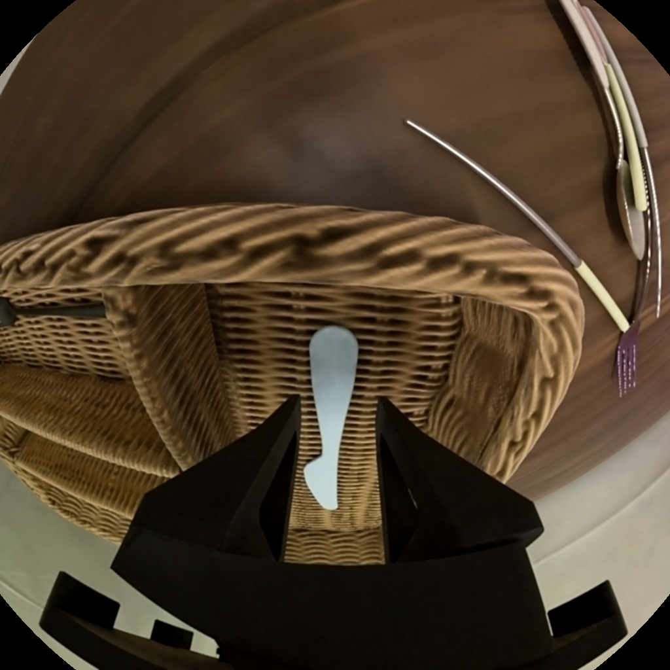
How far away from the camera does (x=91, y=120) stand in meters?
0.076

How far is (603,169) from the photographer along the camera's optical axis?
0.277 feet

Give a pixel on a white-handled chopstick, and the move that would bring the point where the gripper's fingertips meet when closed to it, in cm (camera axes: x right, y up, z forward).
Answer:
(658, 296), offset (20.0, 5.3, -1.6)

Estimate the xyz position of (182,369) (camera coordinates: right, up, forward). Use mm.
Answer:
(-54, -12, 94)

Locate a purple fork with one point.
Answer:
(629, 335)

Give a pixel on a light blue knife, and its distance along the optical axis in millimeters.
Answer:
(327, 362), 128 millimeters

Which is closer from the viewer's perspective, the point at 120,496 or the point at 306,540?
the point at 120,496

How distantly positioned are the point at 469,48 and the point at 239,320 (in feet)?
0.512

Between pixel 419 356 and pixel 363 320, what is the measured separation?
0.032 m

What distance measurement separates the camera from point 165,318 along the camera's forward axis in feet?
0.266

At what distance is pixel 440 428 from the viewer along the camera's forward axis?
0.443 ft

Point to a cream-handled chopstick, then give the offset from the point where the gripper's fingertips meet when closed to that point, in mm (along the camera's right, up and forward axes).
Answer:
(592, 278), offset (133, 59, -6)

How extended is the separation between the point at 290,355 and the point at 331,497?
0.133 meters

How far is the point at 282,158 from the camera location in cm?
9.6

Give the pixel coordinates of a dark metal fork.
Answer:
[6, 306]

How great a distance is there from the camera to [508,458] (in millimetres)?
83

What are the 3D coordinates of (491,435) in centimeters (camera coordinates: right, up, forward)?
(5.8, -3.7, 9.3)

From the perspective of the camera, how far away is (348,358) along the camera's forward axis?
0.416 feet

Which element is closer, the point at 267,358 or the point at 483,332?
the point at 483,332

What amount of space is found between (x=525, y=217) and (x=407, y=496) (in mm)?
124

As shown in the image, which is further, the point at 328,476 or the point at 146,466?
the point at 328,476

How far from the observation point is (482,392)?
0.102 m
